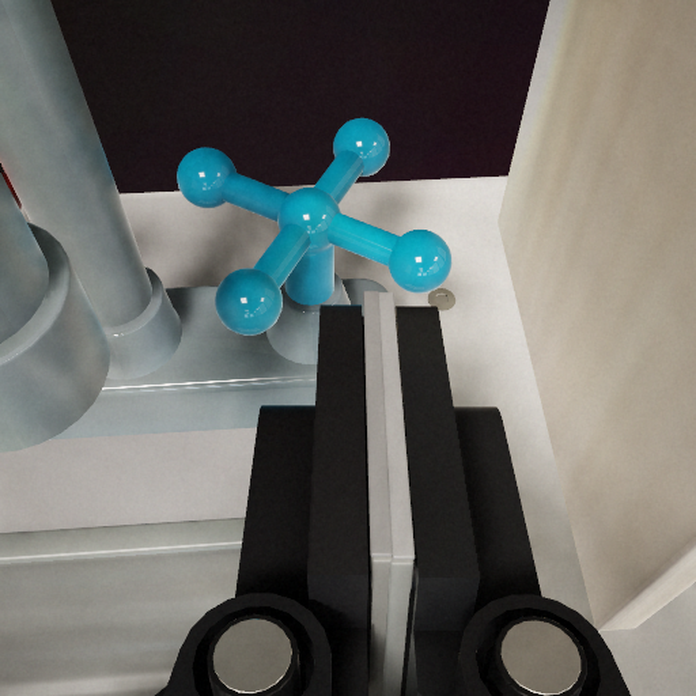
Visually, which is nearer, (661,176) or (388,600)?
(388,600)

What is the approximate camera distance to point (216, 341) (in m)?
0.182

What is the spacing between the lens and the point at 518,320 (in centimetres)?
21.1

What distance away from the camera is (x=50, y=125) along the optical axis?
121mm

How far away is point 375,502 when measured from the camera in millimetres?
67

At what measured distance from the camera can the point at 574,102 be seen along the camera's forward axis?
159 millimetres

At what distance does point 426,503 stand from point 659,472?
0.077 meters

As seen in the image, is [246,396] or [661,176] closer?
[661,176]

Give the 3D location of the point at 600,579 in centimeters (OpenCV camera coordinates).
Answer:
(5.3, 4.9, 16.0)

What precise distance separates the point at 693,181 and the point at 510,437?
0.093 m

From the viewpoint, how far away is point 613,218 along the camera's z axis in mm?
142

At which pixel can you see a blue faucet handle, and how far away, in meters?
[199, 170], 0.153 meters

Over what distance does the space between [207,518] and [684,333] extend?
0.373 ft

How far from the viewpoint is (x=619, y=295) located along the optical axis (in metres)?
0.142

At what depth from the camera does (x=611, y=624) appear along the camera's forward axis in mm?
160

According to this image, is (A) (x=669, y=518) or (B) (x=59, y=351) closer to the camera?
(B) (x=59, y=351)

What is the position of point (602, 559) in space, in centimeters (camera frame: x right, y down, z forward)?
(5.3, 4.4, 15.8)
